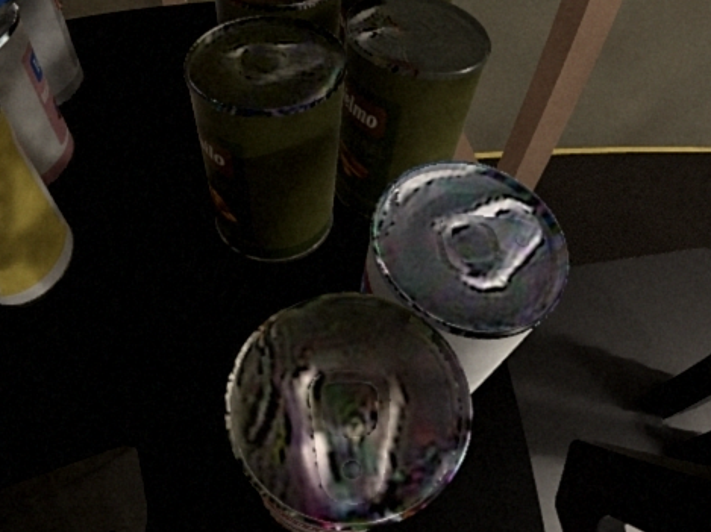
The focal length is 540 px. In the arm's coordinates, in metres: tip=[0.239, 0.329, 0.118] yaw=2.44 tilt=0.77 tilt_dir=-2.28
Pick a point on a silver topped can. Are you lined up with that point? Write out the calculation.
Silver topped can: pixel (454, 259)
Where the gripper would land if lowered straight down: (348, 498)
Gap right in the picture ≈ 0.028 m
Gap up in the picture ≈ 0.057 m
Picture right, in the arm's axes = (cos(yaw), sin(yaw)) = (cos(2.44), sin(2.44)) = (-0.764, 0.645)
Picture up, in the arm's axes = (-sin(yaw), cos(yaw)) = (-0.645, -0.764)
Move = gap right × picture right + gap up × picture up = 0.028 × (-0.764, 0.645) + 0.057 × (-0.645, -0.764) = (-0.058, -0.025) m
Target = tip + move = (0.239, 0.329) + (-0.058, -0.025) = (0.181, 0.304) m
Distance to move = √((-0.058)² + (-0.025)²) = 0.063 m
Lined up (within 0.02 m)? 0.063 ≥ 0.02, so no
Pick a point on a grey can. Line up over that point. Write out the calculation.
Grey can: pixel (329, 381)
Where the gripper would land if lowered straight down: (348, 498)
Gap right in the picture ≈ -0.004 m
Gap up in the picture ≈ 0.026 m
Picture right, in the arm's axes = (cos(yaw), sin(yaw)) = (cos(2.44), sin(2.44)) = (-0.764, 0.645)
Picture up, in the arm's axes = (-sin(yaw), cos(yaw)) = (-0.645, -0.764)
Move = gap right × picture right + gap up × picture up = -0.004 × (-0.764, 0.645) + 0.026 × (-0.645, -0.764) = (-0.014, -0.022) m
Target = tip + move = (0.239, 0.329) + (-0.014, -0.022) = (0.225, 0.307) m
Distance to move = √((-0.014)² + (-0.022)²) = 0.026 m
Lined up before the move (within 0.02 m)? 0.026 ≥ 0.02, so no
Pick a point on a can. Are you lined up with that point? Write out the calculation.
Can: pixel (15, 229)
Where the gripper would land if lowered straight down: (348, 498)
Gap right in the picture ≈ -0.117 m
Gap up in the picture ≈ 0.097 m
Picture right, in the arm's axes = (cos(yaw), sin(yaw)) = (cos(2.44), sin(2.44)) = (-0.764, 0.645)
Picture up, in the arm's axes = (-sin(yaw), cos(yaw)) = (-0.645, -0.764)
Move = gap right × picture right + gap up × picture up = -0.117 × (-0.764, 0.645) + 0.097 × (-0.645, -0.764) = (0.027, -0.150) m
Target = tip + move = (0.239, 0.329) + (0.027, -0.150) = (0.266, 0.179) m
Distance to move = √(0.027² + (-0.150)²) = 0.152 m
Lined up (within 0.02 m)? 0.152 ≥ 0.02, so no
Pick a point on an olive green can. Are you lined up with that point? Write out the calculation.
Olive green can: pixel (291, 78)
Where the gripper would land if lowered straight down: (348, 498)
Gap right in the picture ≈ -0.013 m
Gap up in the picture ≈ 0.125 m
Picture right, in the arm's axes = (cos(yaw), sin(yaw)) = (cos(2.44), sin(2.44)) = (-0.764, 0.645)
Picture up, in the arm's axes = (-sin(yaw), cos(yaw)) = (-0.645, -0.764)
Move = gap right × picture right + gap up × picture up = -0.013 × (-0.764, 0.645) + 0.125 × (-0.645, -0.764) = (-0.071, -0.104) m
Target = tip + move = (0.239, 0.329) + (-0.071, -0.104) = (0.168, 0.225) m
Distance to move = √((-0.071)² + (-0.104)²) = 0.126 m
Lined up (within 0.02 m)? 0.126 ≥ 0.02, so no
